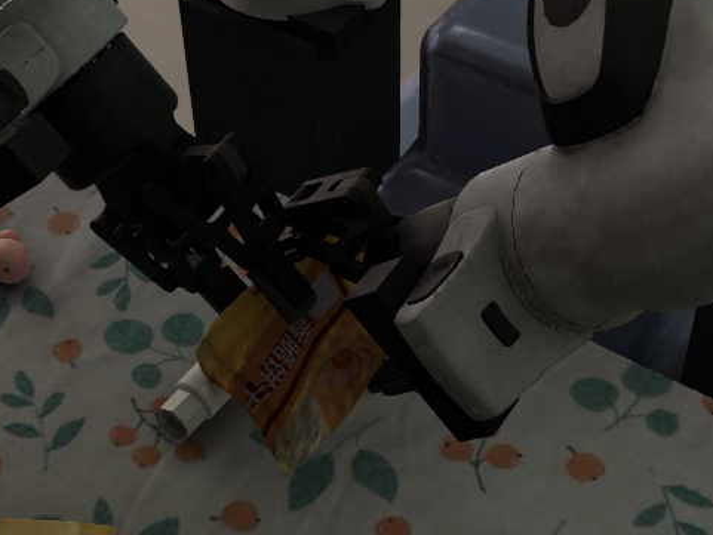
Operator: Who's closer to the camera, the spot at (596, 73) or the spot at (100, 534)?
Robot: The spot at (596, 73).
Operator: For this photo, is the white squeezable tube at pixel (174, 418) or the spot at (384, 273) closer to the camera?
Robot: The spot at (384, 273).
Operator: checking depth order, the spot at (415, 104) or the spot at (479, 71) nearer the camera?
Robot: The spot at (479, 71).
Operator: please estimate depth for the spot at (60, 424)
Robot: 1.07 meters.
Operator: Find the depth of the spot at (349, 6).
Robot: 1.34 meters.
